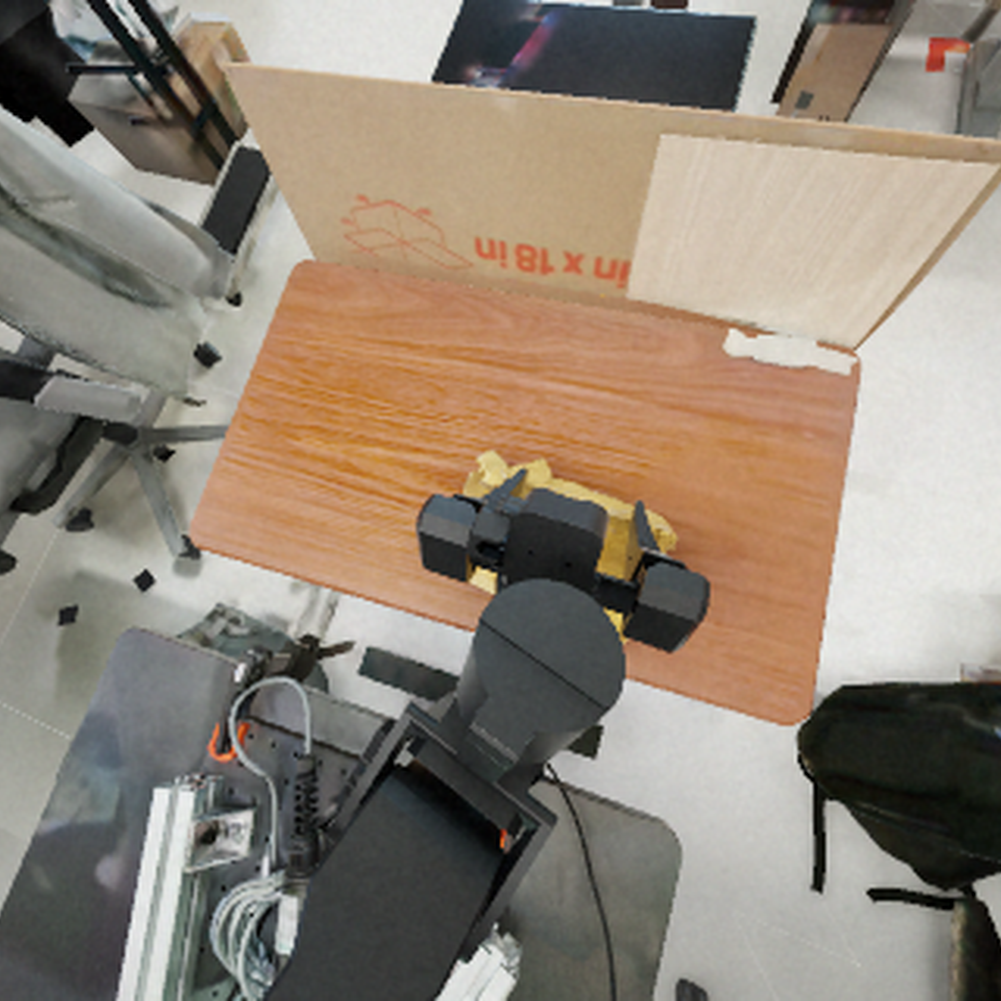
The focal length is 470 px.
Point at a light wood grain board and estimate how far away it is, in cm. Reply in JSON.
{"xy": [783, 248], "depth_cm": 38.4}
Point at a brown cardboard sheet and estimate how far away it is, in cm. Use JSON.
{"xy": [401, 198], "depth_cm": 45.8}
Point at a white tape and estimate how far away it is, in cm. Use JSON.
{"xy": [764, 351], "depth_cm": 43.8}
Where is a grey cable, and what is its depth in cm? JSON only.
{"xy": [245, 968], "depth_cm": 39.6}
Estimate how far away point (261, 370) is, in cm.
51.3
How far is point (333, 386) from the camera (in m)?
0.50
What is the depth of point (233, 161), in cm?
147.6
